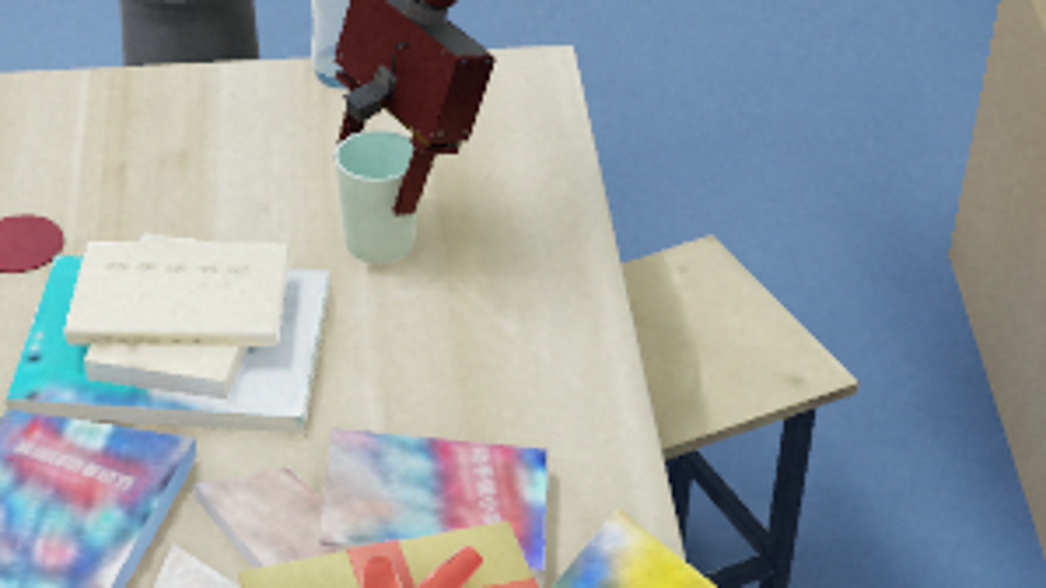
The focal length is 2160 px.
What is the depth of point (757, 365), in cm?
229.6
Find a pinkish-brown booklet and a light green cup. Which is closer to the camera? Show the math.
Pinkish-brown booklet: pixel (271, 523), depth ≈ 173.9 cm
Light green cup: pixel (372, 236), depth ≈ 198.5 cm
Comparison: 173.9 < 198.5
Closer: pinkish-brown booklet
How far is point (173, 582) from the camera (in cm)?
170.9
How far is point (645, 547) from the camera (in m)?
1.696
